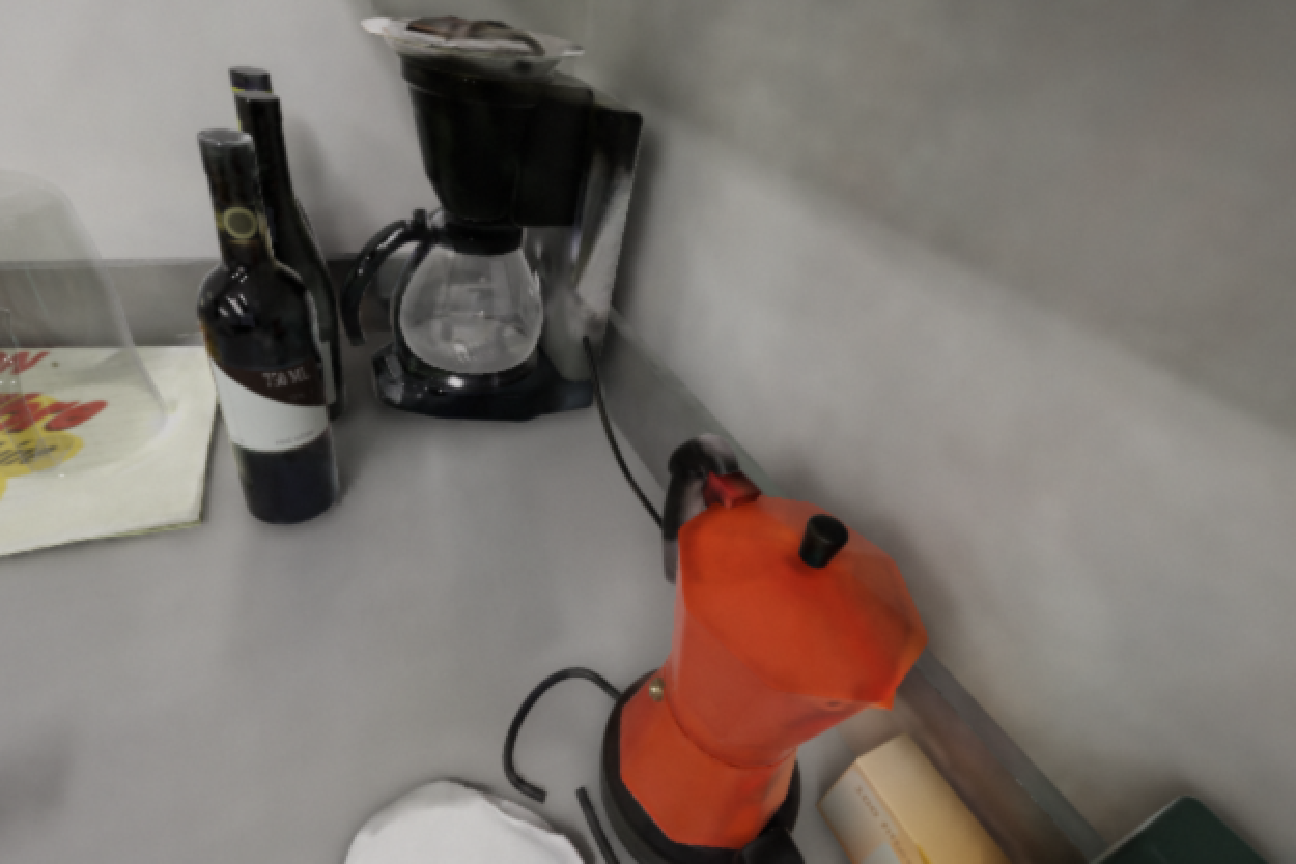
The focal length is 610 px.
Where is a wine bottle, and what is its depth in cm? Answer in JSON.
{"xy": [268, 313], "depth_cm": 40.2}
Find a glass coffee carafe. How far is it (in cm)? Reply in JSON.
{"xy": [459, 301], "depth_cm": 60.1}
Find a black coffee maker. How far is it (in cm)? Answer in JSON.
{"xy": [531, 170], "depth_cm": 54.5}
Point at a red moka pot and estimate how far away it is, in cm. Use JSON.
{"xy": [793, 620], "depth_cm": 24.0}
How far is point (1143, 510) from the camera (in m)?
0.278
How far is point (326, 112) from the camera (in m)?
0.622
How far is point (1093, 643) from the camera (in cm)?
30.4
